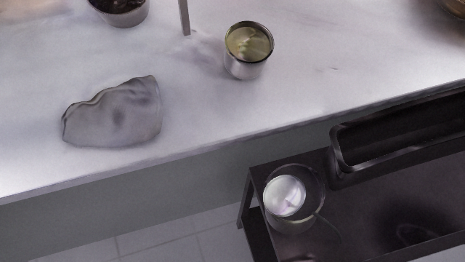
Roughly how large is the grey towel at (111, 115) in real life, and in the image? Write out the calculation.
Actual span ≈ 25.9 cm
Opposite edges: (62, 127), (162, 104)
Span in the image = √((162 − 62)² + (127 − 104)²) = 103 px
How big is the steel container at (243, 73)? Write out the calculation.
Actual span ≈ 15.3 cm
Opposite edges: (232, 75), (259, 23)
Span in the image = √((259 − 232)² + (75 − 23)²) = 59 px
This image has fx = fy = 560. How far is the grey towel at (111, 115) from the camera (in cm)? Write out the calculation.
Distance = focal length × actual span ÷ span in the image = 560 × 25.9 ÷ 103 = 140.8 cm
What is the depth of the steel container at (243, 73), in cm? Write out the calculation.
Distance = focal length × actual span ÷ span in the image = 560 × 15.3 ÷ 59 = 145.2 cm
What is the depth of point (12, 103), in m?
1.448
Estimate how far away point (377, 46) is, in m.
1.579
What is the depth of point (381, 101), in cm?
151.2
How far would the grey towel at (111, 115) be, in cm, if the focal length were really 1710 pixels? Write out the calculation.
Distance = focal length × actual span ÷ span in the image = 1710 × 25.9 ÷ 103 = 430.0 cm
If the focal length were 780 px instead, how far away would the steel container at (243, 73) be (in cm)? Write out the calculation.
Distance = focal length × actual span ÷ span in the image = 780 × 15.3 ÷ 59 = 202.3 cm
